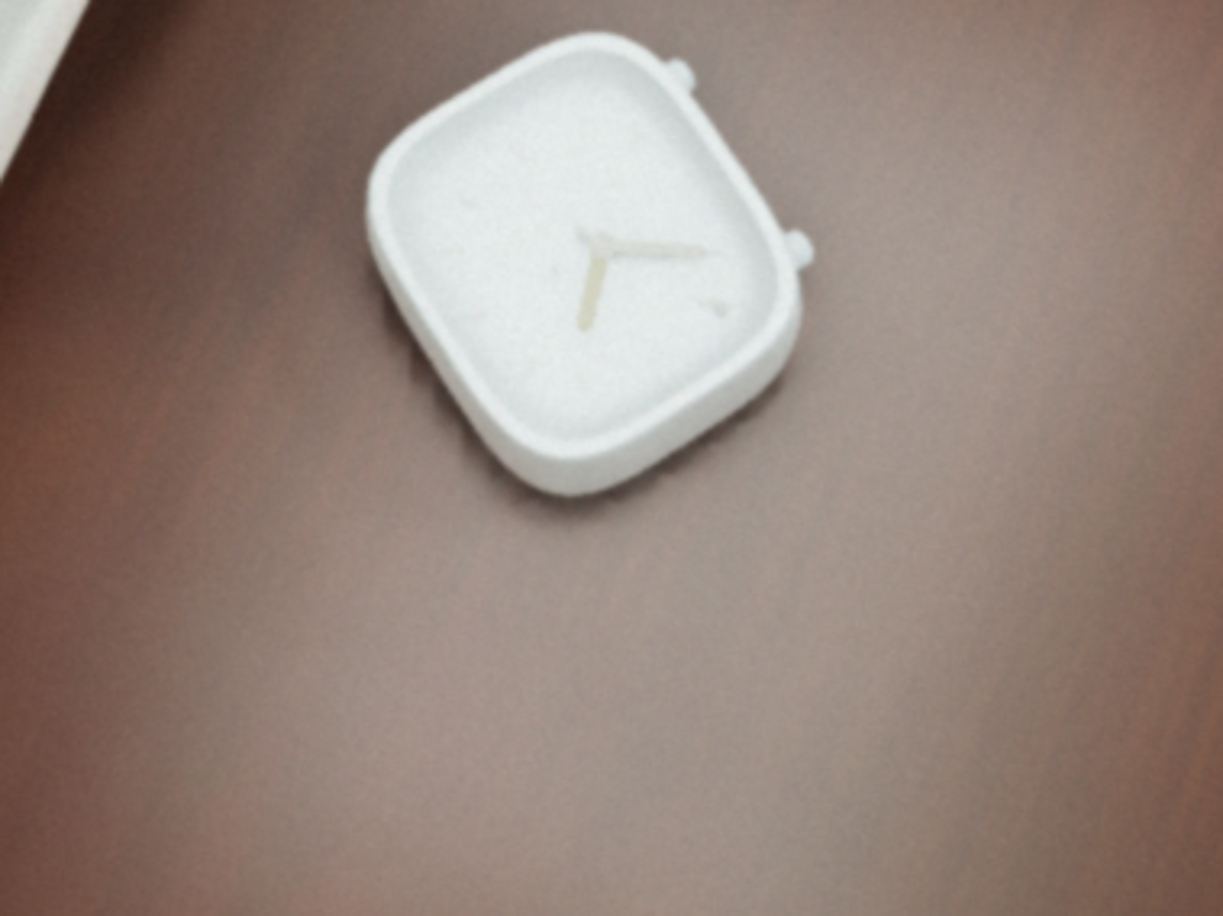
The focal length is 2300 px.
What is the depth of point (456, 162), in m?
0.527
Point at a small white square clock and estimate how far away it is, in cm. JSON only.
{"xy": [601, 356], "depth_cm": 51.6}
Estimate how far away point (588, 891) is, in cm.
51.2
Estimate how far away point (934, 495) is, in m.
0.542
